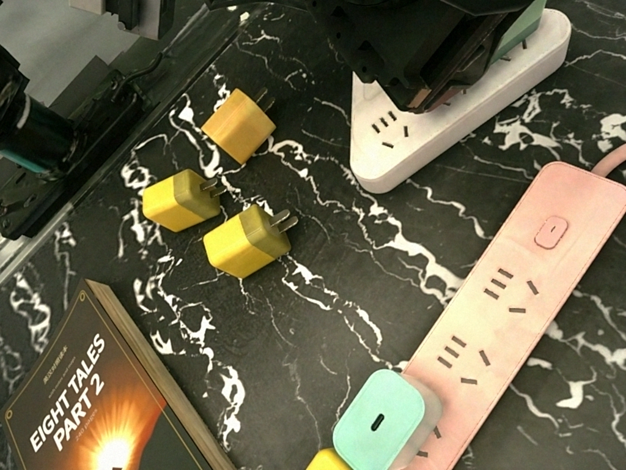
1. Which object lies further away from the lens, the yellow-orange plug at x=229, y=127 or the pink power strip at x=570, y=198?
I'd go with the yellow-orange plug.
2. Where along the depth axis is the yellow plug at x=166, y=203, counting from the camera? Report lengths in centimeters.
33.7 centimetres, roughly.
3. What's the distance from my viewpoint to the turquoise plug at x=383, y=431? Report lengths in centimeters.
Its depth is about 18.8 centimetres.
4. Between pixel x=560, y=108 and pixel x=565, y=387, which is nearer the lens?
Pixel x=565, y=387 is nearer the lens.
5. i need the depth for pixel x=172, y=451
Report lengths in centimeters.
Its depth is about 28.4 centimetres.
